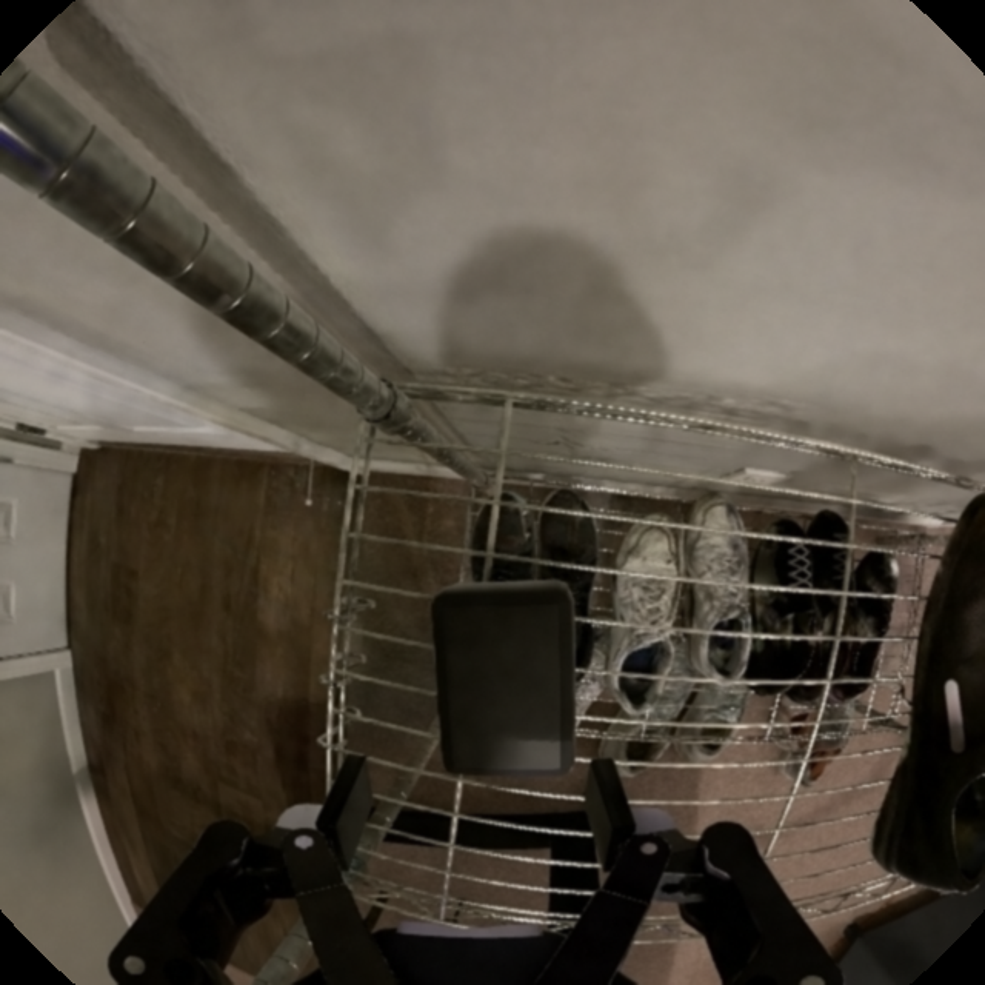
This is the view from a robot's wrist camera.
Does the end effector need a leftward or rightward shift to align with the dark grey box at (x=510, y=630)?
right

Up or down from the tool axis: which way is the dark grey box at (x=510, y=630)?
up

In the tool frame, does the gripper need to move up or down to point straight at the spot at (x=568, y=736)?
down

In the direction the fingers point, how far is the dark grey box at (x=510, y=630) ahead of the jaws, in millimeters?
73 mm

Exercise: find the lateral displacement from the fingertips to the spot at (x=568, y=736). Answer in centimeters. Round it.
right: 4 cm

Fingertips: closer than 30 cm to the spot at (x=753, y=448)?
no

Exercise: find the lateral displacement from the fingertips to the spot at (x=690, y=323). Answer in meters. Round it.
right: 0.10 m

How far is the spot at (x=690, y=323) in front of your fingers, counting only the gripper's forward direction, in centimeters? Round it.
7 cm

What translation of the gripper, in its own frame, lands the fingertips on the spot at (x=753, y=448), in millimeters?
right: 273 mm / up: 120 mm / forward: 277 mm

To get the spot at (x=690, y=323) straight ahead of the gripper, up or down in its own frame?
up

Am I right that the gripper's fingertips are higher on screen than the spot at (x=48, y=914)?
yes

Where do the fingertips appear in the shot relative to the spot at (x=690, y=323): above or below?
below

